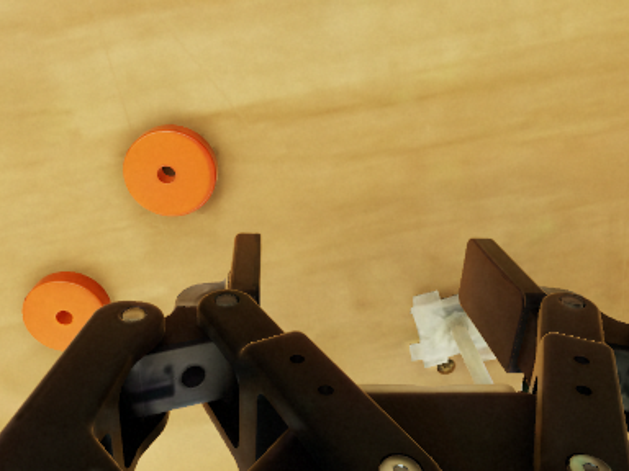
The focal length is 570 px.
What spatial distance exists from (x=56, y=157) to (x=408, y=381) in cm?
19.4

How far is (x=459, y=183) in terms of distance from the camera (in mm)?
249

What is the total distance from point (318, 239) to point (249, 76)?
3.00 inches

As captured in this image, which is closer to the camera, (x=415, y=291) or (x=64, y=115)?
(x=64, y=115)

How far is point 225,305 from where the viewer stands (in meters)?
0.118

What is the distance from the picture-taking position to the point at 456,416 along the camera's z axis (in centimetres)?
9.4

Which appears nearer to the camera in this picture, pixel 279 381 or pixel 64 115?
pixel 279 381

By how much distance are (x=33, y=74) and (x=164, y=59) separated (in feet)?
0.168

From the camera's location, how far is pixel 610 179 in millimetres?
253

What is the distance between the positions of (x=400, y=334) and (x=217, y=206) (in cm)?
10.7

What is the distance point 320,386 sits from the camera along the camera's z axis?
0.293ft

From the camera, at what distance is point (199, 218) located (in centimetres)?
24.7

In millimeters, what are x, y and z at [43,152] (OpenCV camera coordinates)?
(-111, -34, 232)

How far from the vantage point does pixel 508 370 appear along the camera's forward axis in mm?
143

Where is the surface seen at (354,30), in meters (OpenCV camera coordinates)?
(0.015, -0.079, 0.222)

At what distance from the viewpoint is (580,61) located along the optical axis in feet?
0.761

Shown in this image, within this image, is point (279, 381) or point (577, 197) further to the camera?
point (577, 197)
